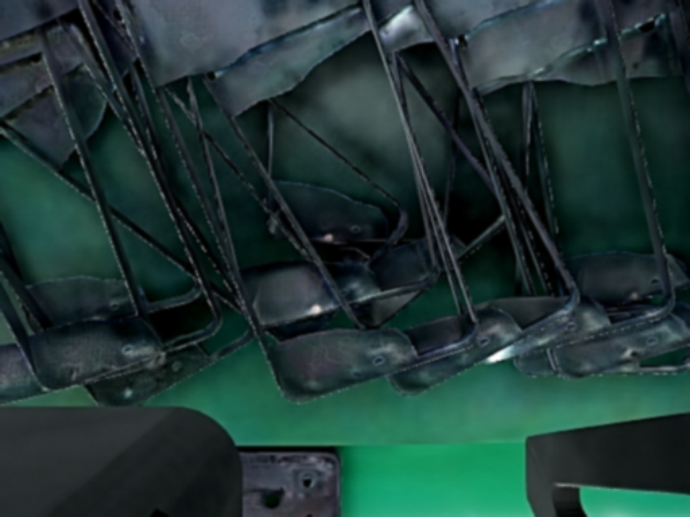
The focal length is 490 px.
Question: Must the jaws be moved left so they line up with the surface at [475, 510]?
Answer: no

Question: lateral/vertical alignment correction for the surface at [555, 27]
I need it in mm.
Answer: right: 83; up: 133

Question: Could you work out how far sideways the hand must move to line up with the surface at [578, 35] (mm)?
Answer: right: 91

Question: Estimate how much forward motion is left before the fingertips draw level with the surface at [475, 510]. I need it in mm. Leave out the unit.
Answer: 141

Question: Along the approach vector, what's the offset from the TCP to the surface at [555, 27] (mm)? Leave out the unit.
Answer: 56

Question: How deep is the surface at [578, 35] relative to the fingertips, in the gripper's pointing direction (mm)? Leave out the unit.
Answer: 56

